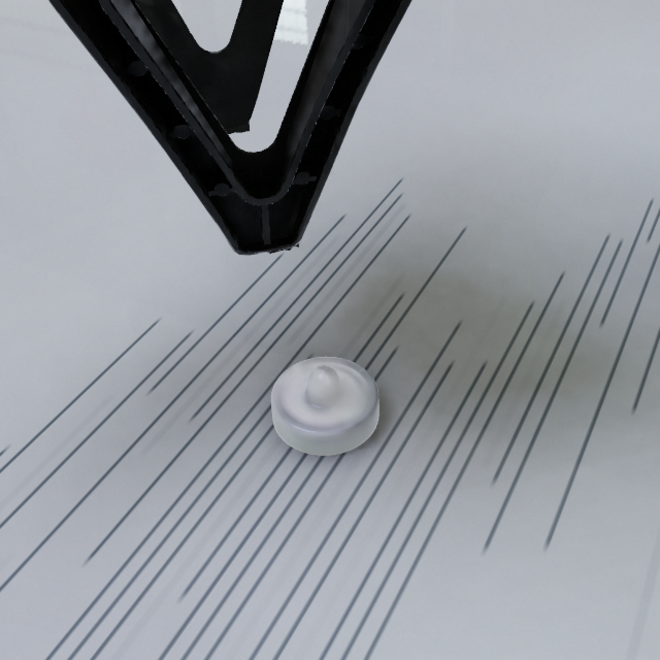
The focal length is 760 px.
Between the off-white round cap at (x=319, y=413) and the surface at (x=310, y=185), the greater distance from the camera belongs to the off-white round cap at (x=319, y=413).
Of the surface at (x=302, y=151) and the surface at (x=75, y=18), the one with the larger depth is the surface at (x=302, y=151).
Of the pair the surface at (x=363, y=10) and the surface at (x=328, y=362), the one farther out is the surface at (x=328, y=362).
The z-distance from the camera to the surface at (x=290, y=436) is 201 mm.
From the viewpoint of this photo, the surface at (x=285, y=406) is 204 mm away.
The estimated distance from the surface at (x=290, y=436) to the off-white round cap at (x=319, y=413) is 10 mm.
